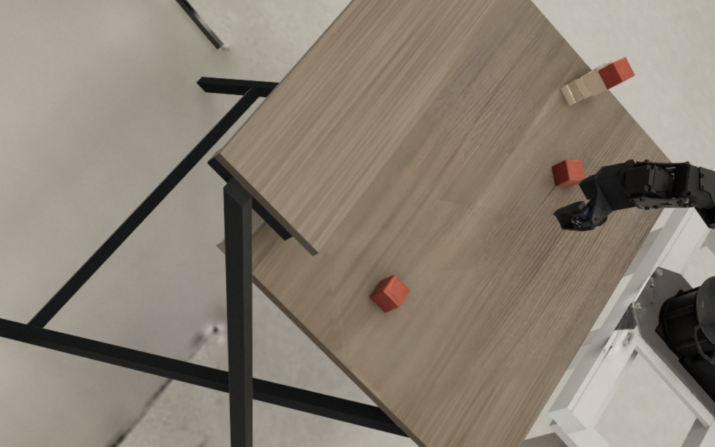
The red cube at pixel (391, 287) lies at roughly 5.3 ft from the camera.
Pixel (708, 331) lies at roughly 5.9 ft from the camera.
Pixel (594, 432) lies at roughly 6.0 ft from the camera.
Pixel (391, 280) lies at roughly 5.3 ft from the camera.
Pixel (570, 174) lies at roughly 6.0 ft from the camera.
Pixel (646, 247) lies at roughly 7.1 ft from the camera.
